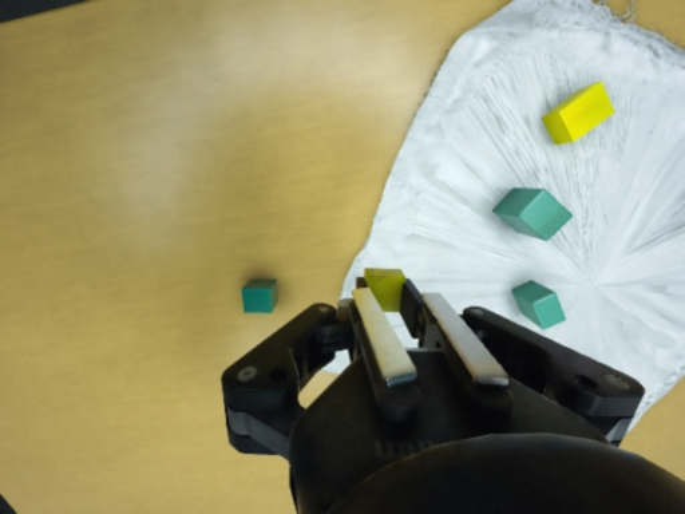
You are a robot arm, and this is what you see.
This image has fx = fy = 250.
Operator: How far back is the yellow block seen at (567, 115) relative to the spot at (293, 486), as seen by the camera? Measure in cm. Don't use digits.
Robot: Fourteen centimetres.
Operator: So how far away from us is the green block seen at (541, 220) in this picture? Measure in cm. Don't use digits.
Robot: Twenty-one centimetres.
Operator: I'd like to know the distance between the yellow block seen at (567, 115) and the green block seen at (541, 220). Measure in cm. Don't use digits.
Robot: Nine centimetres.
